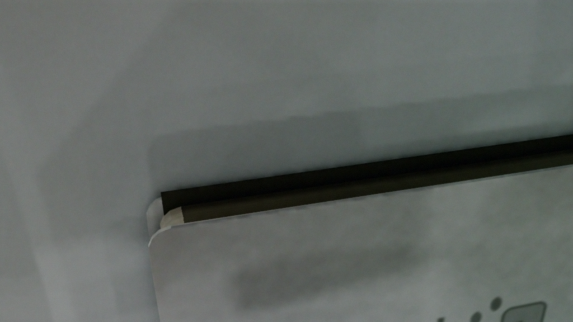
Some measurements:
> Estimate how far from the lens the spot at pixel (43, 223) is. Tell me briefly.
Estimated at 3.9 inches.
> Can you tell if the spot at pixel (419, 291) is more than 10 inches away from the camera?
No.
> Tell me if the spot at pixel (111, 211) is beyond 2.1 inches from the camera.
Yes.
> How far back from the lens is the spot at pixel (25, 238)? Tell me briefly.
Looks like 3.9 inches.
